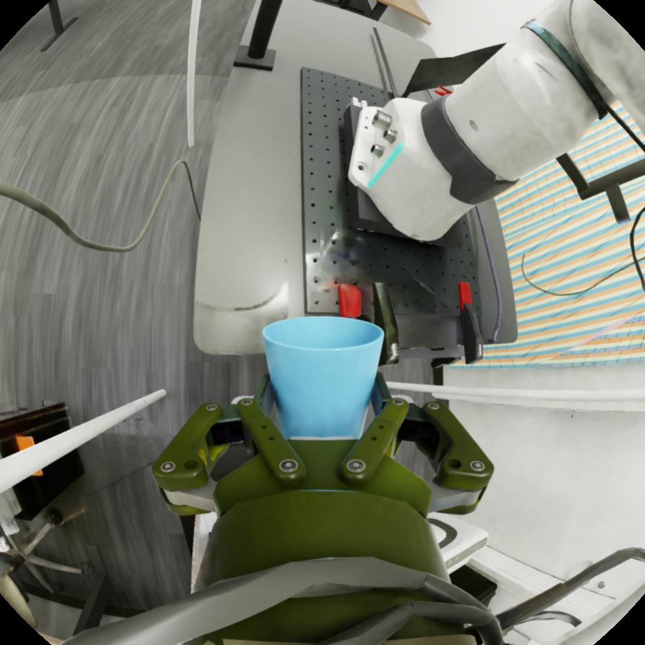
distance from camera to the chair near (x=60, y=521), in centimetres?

Around 75.0 cm

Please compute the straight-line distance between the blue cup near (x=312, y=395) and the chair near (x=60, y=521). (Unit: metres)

Around 1.682 m

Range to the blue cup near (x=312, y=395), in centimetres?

Around 15.7 cm

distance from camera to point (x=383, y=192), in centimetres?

Around 30.5 cm

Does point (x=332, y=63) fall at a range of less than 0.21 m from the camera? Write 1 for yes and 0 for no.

0

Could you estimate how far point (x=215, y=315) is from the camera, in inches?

Around 11.9 in

